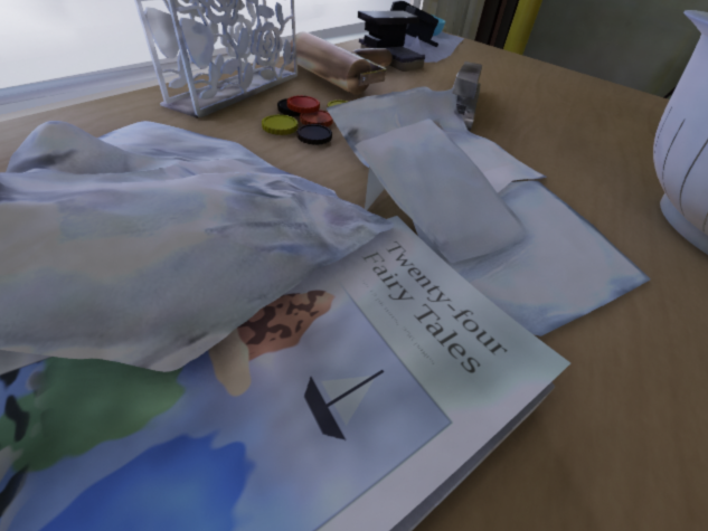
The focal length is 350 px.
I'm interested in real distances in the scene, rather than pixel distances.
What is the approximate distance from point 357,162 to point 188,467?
0.238 m

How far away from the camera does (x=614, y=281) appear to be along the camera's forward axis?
220 millimetres

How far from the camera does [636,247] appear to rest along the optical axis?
24.6 centimetres

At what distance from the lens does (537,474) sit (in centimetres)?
15.4

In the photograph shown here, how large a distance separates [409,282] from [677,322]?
0.186 meters

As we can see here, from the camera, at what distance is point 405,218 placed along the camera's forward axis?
0.841 feet

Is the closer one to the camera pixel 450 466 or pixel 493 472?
pixel 450 466

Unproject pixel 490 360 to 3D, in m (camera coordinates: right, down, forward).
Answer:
(0.058, 0.036, 0.144)

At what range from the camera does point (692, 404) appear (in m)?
0.169

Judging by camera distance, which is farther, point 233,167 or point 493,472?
point 233,167

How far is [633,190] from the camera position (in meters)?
0.301

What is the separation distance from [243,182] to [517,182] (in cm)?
23.1

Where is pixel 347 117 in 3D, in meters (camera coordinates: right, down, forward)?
(-0.003, -0.135, 0.294)

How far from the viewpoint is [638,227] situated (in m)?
0.262

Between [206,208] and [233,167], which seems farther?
[233,167]

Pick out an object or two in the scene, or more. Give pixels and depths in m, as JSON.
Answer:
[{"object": "copper-pink roller", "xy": [336, 67], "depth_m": 0.380}, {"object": "black mounting block", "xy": [388, 29], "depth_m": 0.467}, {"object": "white crumpled paper", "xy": [22, 257], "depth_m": 0.146}, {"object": "paper towel", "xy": [424, 183], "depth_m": 0.227}]

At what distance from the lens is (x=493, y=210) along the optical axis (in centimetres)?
24.6

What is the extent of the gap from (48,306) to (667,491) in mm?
252
